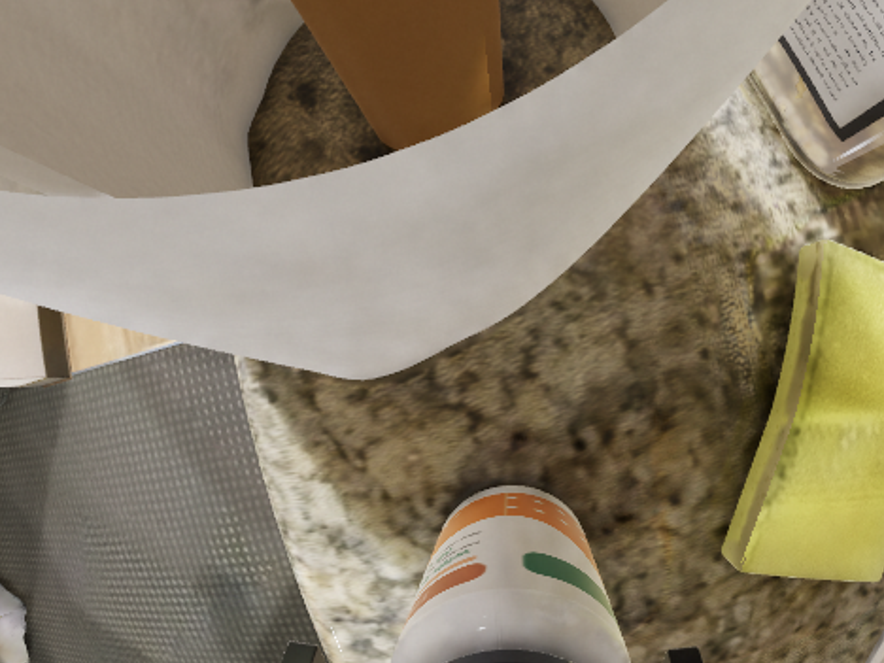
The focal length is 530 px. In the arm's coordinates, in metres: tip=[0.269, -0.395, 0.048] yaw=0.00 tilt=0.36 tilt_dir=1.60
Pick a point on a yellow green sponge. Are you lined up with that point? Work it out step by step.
Yellow green sponge: pixel (792, 501)
Spot straight below the gripper: (499, 559)
Gap right in the picture ≈ 0.096 m
Gap up in the picture ≈ 0.020 m
Picture right, in the arm's axes = (cos(yaw), sin(yaw)) = (cos(0.00), sin(0.00)) = (1.000, 0.000)
Picture up, in the arm's axes = (-sin(yaw), cos(yaw)) = (0.000, 1.000)
Move = gap right × picture right + gap up × picture up = 0.096 × (1.000, 0.000) + 0.020 × (0.000, 1.000) = (0.096, 0.020) m
Target = tip + move = (0.269, -0.395) + (0.096, 0.020) = (0.365, -0.375) m
Length of the move = √(0.096² + 0.020²) = 0.098 m
Lined up (within 0.02 m)? 0.098 ≥ 0.02, so no
